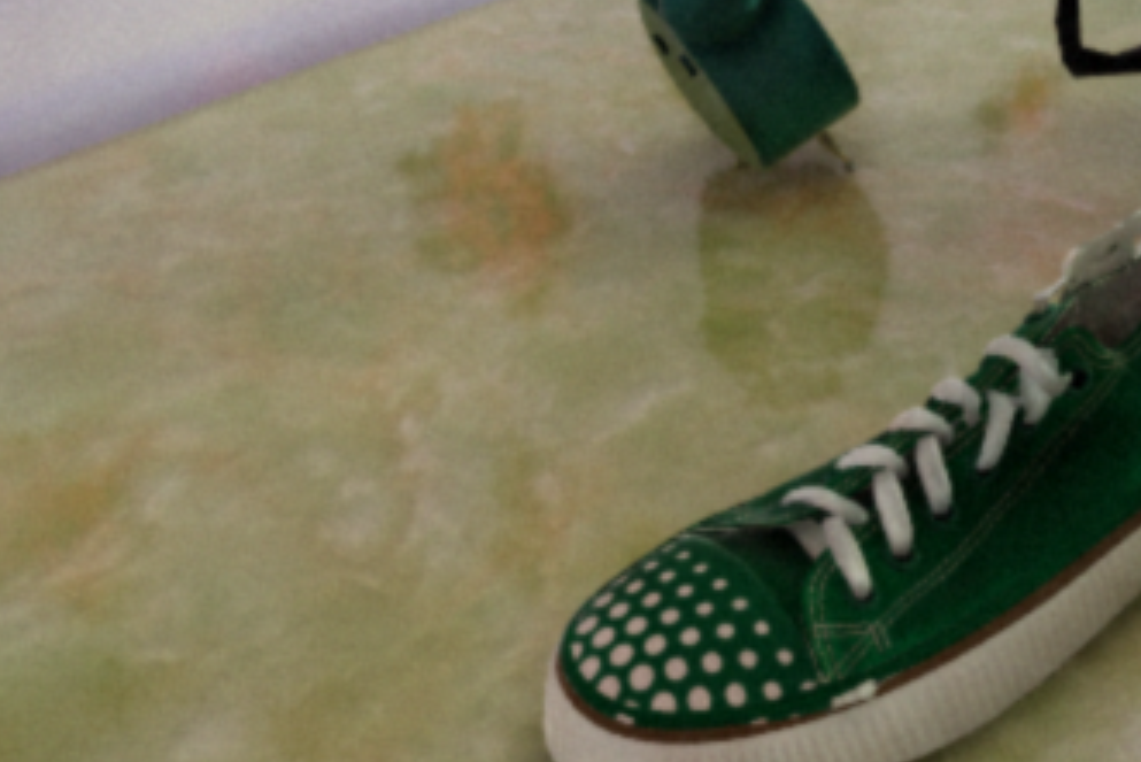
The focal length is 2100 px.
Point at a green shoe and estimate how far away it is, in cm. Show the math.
Pixel: (939, 639)
Opposite edges: (866, 441), (1025, 696)
Apparent size = √((1025 - 866)² + (696 - 441)²) = 301 px
Physical size ≈ 7.5 cm
Depth = focal length × physical size / apparent size = 2100 × 7.5 / 301 = 52.3 cm
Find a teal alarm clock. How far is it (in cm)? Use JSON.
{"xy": [791, 70], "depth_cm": 75.8}
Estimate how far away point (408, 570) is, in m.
0.617
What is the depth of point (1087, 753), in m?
0.496
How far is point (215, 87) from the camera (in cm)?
104.4
